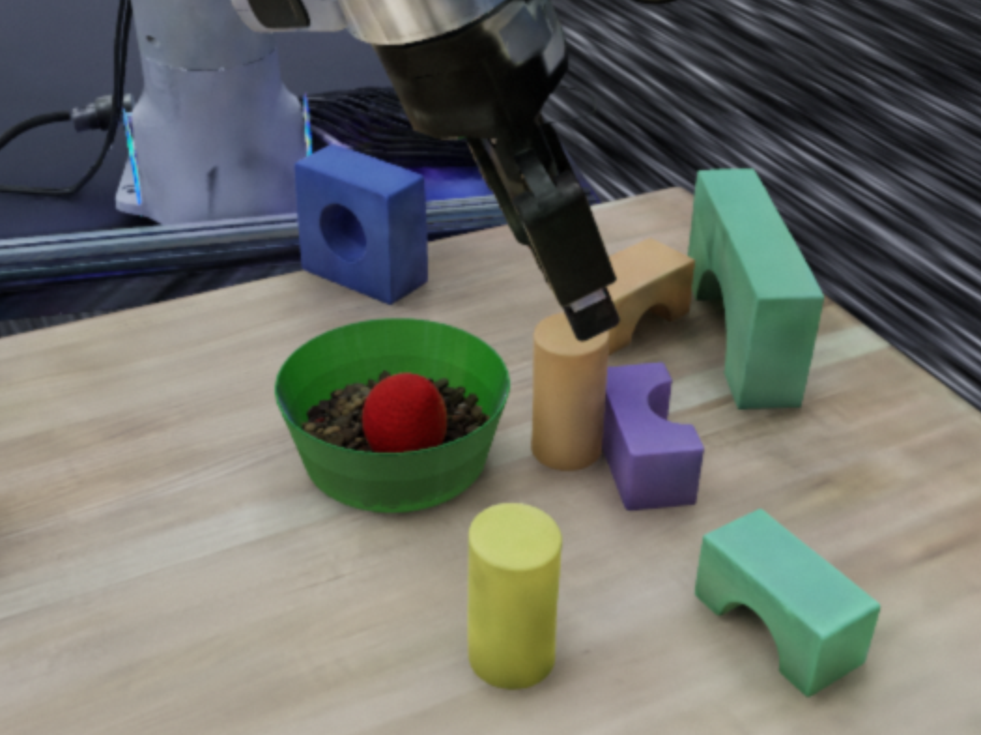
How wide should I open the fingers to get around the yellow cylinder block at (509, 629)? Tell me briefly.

The yellow cylinder block at (509, 629): about 3.8 cm.

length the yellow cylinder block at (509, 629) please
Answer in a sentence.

I'd guess 8.3 cm.

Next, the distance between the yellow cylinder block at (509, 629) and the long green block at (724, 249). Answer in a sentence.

It's about 30.6 cm.

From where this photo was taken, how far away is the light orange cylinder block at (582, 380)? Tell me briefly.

Around 62.0 cm.

